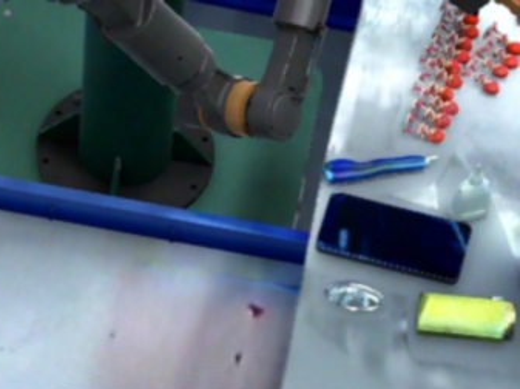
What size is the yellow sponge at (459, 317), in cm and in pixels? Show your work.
Actual size ≈ 11.4 cm
Opposite edges: (418, 313), (515, 323)
Size in pixels = √((515 − 418)² + (323 − 313)²) = 98 px
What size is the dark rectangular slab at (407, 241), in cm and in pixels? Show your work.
Actual size ≈ 17.5 cm
Opposite edges: (322, 220), (465, 256)
Size in pixels = √((465 − 322)² + (256 − 220)²) = 147 px
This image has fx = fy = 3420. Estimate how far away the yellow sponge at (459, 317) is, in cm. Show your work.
Distance from the camera = focal length × actual size / size in pixels = 3420 × 11.4 / 98 = 397.8 cm
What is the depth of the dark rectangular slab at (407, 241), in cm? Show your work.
Distance from the camera = focal length × actual size / size in pixels = 3420 × 17.5 / 147 = 407.1 cm
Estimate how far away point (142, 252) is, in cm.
434.1
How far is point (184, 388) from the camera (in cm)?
422.4
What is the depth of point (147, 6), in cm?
393.9
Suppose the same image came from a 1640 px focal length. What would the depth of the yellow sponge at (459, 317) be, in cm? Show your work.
Distance from the camera = focal length × actual size / size in pixels = 1640 × 11.4 / 98 = 190.8 cm
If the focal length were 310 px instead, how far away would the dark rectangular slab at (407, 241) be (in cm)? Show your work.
Distance from the camera = focal length × actual size / size in pixels = 310 × 17.5 / 147 = 36.9 cm
